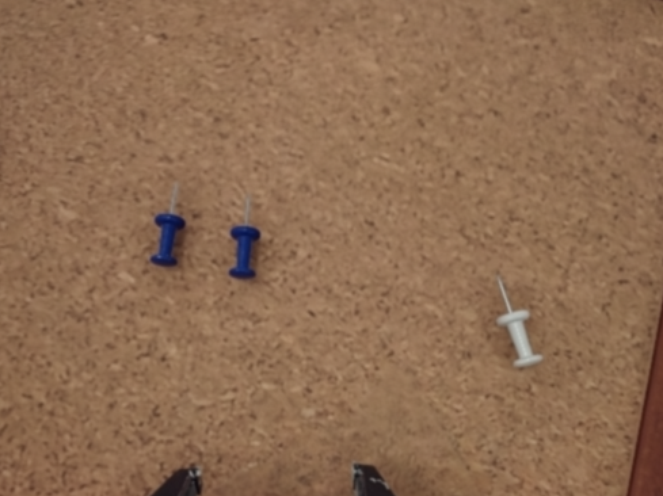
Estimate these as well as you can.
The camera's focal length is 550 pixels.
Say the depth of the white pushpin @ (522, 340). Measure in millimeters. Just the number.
130
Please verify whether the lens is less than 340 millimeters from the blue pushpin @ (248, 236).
Yes.
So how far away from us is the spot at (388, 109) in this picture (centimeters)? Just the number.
16.3
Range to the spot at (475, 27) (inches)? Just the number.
7.0
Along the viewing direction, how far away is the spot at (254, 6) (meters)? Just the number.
0.179
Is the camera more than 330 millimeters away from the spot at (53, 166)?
No.
